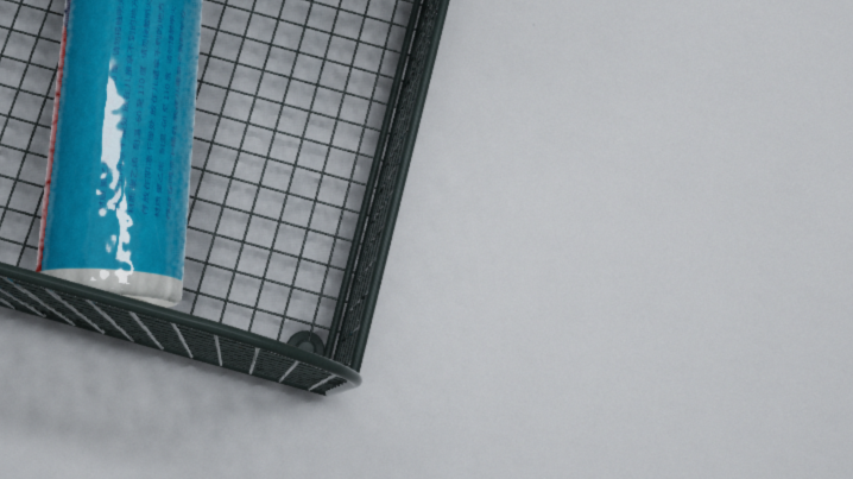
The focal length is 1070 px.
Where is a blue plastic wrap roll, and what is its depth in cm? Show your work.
Position in the image: (134, 111)
Endpoints: (65, 0), (201, 13)
Span in pixels = sqrt((201 - 65)^2 + (13 - 0)^2) = 137 px
Real span: about 5.7 cm
Distance from the camera = focal length * real span / span in pixels = 1070 * 5.7 / 137 = 44.5 cm
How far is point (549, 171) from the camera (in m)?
0.491
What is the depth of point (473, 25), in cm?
51.0
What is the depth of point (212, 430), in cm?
44.6
